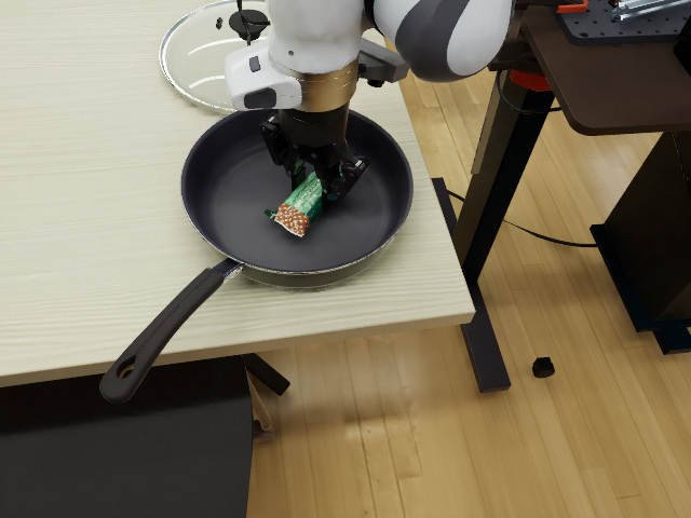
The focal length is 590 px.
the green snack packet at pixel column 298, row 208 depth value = 0.71 m
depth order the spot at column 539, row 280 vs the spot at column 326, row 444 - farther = the spot at column 539, row 280
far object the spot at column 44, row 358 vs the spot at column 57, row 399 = the spot at column 57, row 399
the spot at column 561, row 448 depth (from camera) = 1.32 m
